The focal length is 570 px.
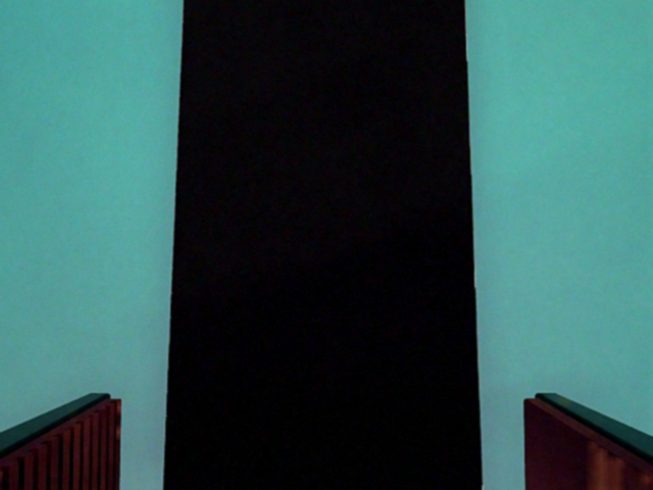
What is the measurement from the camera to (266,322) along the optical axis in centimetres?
13.5

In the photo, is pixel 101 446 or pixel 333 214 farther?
pixel 333 214

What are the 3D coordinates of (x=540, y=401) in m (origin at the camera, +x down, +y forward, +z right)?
(0.033, 0.119, 0.045)

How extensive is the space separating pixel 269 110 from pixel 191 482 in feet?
0.296

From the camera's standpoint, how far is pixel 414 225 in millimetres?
138

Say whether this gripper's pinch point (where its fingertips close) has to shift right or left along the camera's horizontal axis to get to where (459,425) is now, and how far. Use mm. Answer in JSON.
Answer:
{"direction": "right", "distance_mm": 31}

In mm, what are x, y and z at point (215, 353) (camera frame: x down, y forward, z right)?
(26, 134, -26)

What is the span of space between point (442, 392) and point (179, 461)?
6.3 cm

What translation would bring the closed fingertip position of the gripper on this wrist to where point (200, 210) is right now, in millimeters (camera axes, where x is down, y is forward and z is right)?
(-53, 1, -30)

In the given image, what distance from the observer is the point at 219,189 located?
13.9 centimetres

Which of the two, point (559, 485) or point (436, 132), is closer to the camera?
point (559, 485)

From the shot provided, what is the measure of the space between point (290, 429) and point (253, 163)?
0.064 m

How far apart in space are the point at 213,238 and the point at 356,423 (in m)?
0.055

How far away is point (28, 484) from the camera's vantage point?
0.084 metres

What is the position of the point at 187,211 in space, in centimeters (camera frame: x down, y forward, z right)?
(-0.8, 13.9, -3.4)

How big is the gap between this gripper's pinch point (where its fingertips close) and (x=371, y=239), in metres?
0.047

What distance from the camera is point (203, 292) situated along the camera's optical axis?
13.6cm

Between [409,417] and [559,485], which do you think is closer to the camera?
[559,485]

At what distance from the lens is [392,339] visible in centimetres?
13.4

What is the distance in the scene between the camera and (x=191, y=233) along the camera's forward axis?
0.138 m

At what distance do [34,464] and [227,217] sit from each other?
6.8 cm

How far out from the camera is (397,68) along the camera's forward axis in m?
0.144

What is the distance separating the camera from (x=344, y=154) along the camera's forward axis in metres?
0.140
